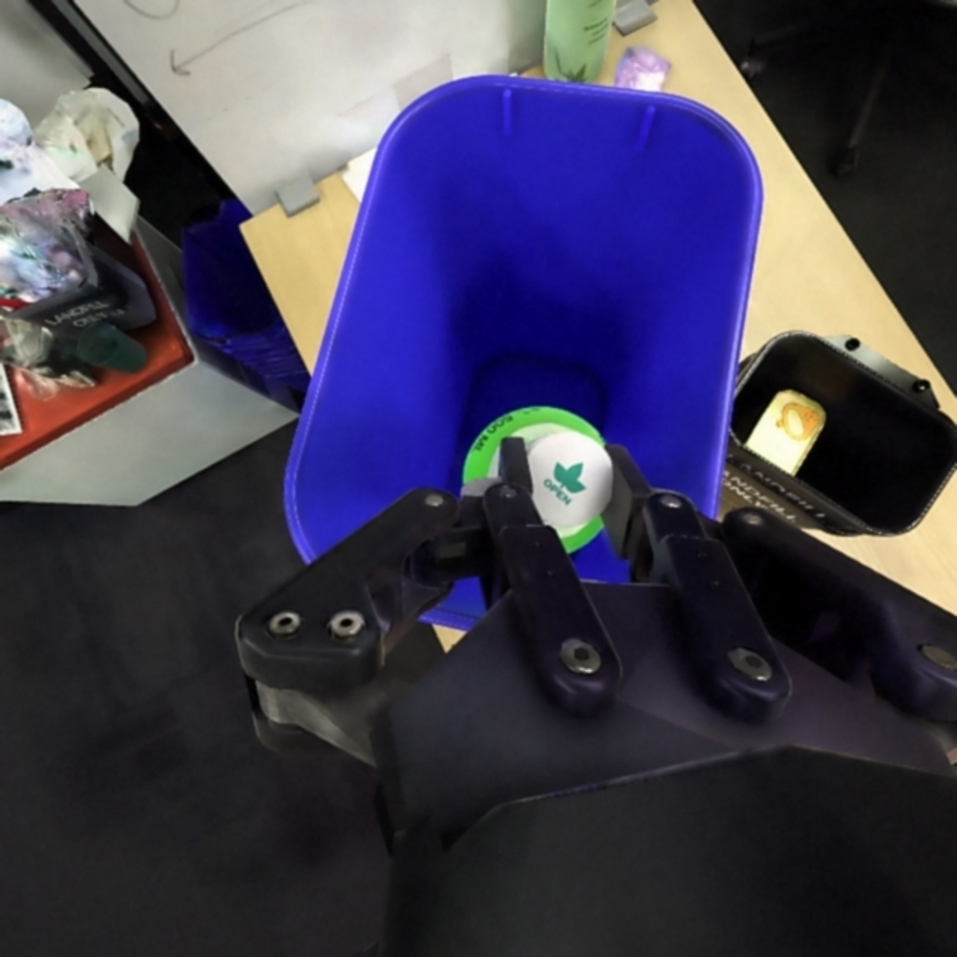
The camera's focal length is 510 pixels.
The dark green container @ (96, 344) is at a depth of 35 inches.
